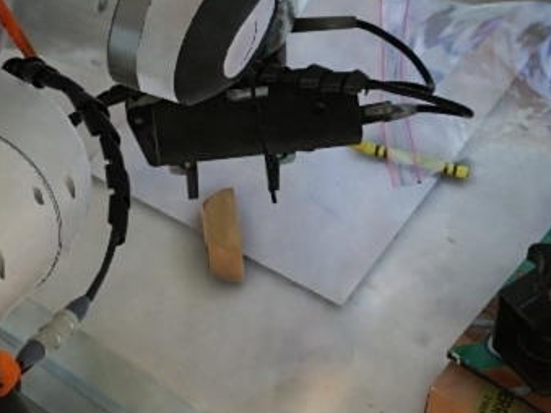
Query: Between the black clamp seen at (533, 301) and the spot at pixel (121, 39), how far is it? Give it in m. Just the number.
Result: 0.36
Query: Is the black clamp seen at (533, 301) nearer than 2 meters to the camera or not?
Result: No
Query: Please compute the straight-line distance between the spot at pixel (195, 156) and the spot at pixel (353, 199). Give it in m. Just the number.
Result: 0.30
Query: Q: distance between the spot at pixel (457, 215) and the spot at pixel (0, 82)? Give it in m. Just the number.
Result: 0.61
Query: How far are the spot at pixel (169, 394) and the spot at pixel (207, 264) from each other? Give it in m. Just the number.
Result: 0.11
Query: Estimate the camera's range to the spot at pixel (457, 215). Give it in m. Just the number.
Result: 2.58
